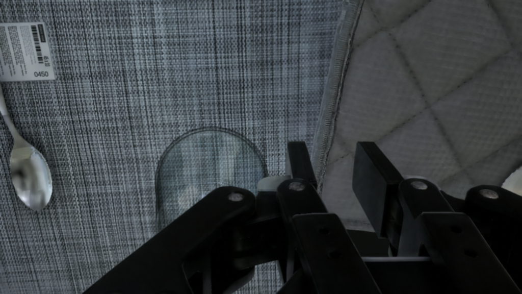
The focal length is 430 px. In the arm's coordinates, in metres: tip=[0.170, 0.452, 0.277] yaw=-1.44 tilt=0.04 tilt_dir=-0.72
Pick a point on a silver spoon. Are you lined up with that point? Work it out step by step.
Silver spoon: at (29, 189)
Going straight down, the gripper lands at: (280, 71)
Gap right in the picture ≈ -0.216 m
Gap up in the picture ≈ -0.101 m
Picture right, in the arm's axes = (cos(yaw), sin(yaw)) = (cos(-1.44), sin(-1.44)) = (0.130, -0.991)
Picture up, in the arm's axes = (-sin(yaw), cos(yaw)) = (0.991, 0.130)
Move = gap right * picture right + gap up * picture up = -0.216 * (0.130, -0.991) + (-0.101) * (0.991, 0.130) = (-0.128, 0.201) m
Target = tip + move = (0.170, 0.452) + (-0.128, 0.201) = (0.042, 0.653) m
Distance to move = sqrt((-0.128)^2 + 0.201^2) = 0.238 m
Lined up (within 0.02 m)? 0.238 >= 0.02, so no
